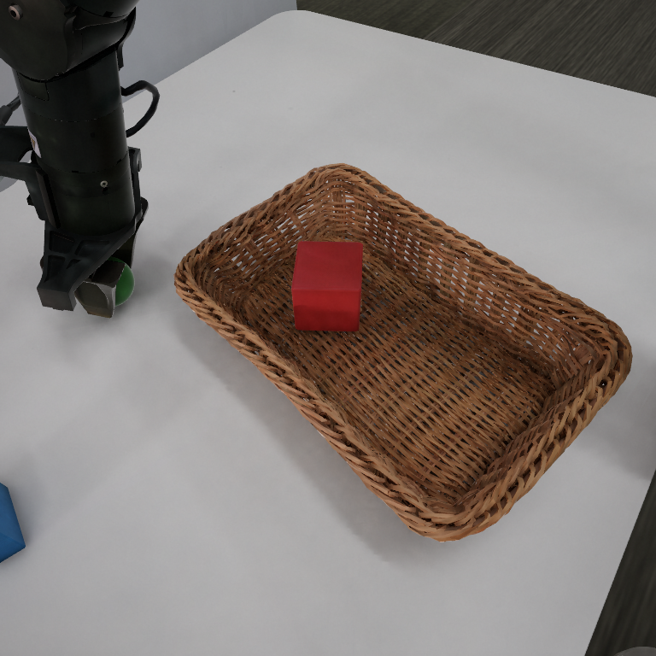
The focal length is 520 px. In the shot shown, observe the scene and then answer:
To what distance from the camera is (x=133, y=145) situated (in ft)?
2.041

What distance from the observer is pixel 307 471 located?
14.16 inches

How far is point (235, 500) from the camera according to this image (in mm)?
350

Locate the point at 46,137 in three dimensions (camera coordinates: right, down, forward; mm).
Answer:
(-168, -113, 312)

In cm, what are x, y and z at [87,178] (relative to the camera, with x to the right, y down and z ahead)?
(-15.4, -9.6, 33.5)

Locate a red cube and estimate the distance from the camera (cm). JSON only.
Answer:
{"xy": [326, 285], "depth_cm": 36.7}

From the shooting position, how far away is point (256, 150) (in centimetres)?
60.1

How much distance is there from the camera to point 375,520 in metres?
0.336

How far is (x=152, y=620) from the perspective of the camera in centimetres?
30.8

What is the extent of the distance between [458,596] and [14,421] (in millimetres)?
339

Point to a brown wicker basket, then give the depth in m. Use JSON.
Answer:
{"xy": [562, 424], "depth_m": 0.295}

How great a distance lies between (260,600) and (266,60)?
2.261 feet

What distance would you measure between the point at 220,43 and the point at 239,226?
19.63 inches

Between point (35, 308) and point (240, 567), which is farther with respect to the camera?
point (35, 308)

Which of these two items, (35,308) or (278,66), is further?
(278,66)

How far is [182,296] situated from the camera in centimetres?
38.4

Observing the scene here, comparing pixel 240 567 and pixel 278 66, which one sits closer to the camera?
pixel 240 567

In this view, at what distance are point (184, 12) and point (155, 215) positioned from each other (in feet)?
1.155

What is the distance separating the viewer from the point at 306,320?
1.295ft
